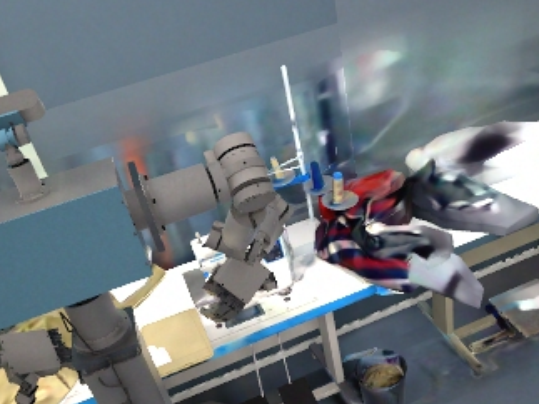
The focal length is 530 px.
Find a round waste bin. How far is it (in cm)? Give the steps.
Location: (382, 403)
Edges: (361, 392), (407, 369)
Apparent span = √((407 − 361)² + (392 − 369)²) = 51 px
True span ≈ 19.8 cm
Distance from the camera = focal length × true span ÷ apparent span = 530 × 19.8 ÷ 51 = 205.8 cm
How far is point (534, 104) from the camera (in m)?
2.369
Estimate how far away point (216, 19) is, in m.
1.765
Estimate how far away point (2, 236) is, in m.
0.978
